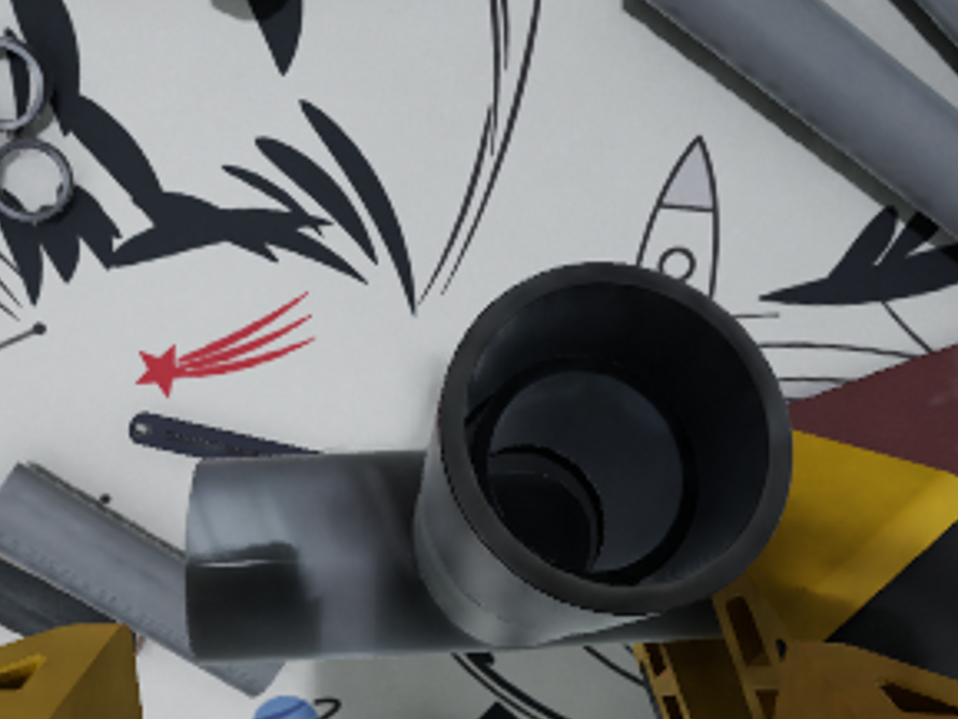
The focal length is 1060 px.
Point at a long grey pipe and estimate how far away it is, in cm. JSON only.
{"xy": [774, 24], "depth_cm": 24.8}
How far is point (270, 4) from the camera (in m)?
0.263
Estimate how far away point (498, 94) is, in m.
0.273
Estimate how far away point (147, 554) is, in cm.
28.2
